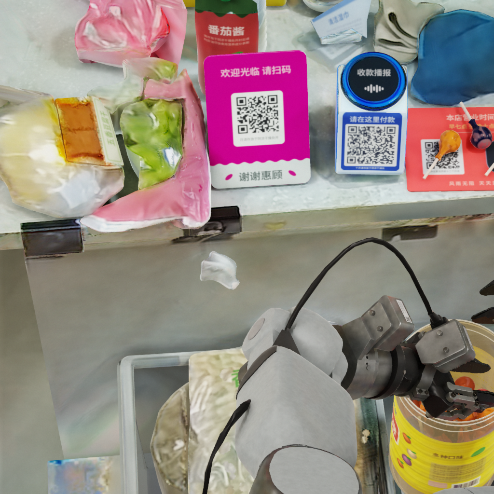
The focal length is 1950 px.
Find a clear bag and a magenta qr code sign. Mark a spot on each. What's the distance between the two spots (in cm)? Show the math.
Clear bag: pixel (61, 196), depth ~ 218.6 cm
Magenta qr code sign: pixel (244, 100), depth ~ 218.2 cm
Difference across the image ~ 23.1 cm
Depth difference = 218.6 - 218.2 = 0.4 cm
Total distance = sqrt(difference across the image**2 + depth difference**2) = sqrt(23.1**2 + 0.4**2) = 23.1 cm
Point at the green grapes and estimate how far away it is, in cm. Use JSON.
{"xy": [130, 113], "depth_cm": 220.0}
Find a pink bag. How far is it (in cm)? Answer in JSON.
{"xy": [192, 190], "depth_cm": 218.2}
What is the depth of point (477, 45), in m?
2.32
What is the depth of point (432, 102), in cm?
229.3
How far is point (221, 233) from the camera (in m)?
2.24
